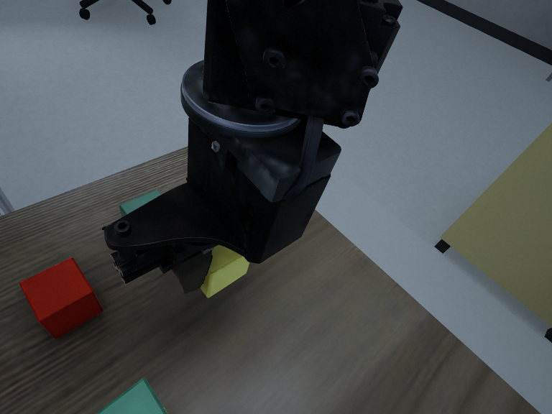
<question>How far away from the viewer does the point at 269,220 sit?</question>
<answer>102 millimeters</answer>
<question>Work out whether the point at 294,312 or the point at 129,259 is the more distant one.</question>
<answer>the point at 294,312</answer>
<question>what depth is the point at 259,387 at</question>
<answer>200 millimeters</answer>
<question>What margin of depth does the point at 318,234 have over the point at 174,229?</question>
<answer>166 millimeters</answer>
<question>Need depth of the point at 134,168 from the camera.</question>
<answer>295 millimeters</answer>
